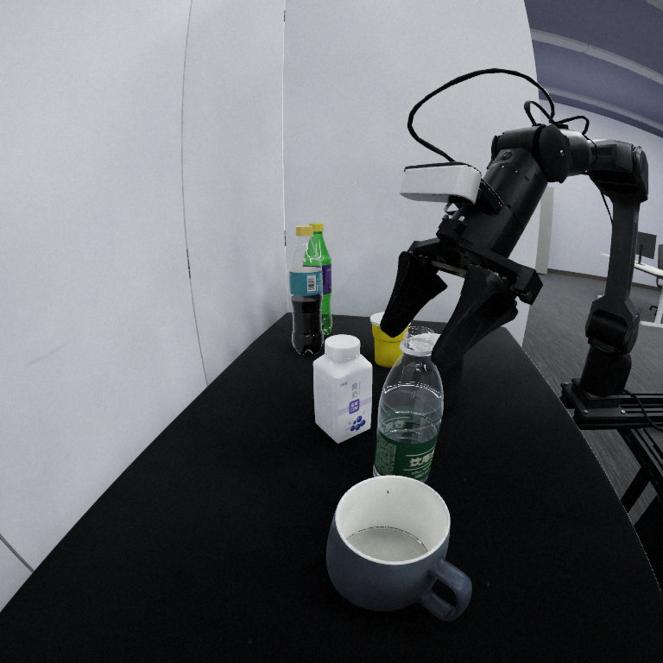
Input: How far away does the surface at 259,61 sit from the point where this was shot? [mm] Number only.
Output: 534
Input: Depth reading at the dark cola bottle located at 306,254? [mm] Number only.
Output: 562
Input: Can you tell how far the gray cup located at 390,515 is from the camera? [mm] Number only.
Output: 253
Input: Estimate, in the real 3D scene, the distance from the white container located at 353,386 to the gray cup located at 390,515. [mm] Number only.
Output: 157
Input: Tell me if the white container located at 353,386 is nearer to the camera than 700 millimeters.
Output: yes
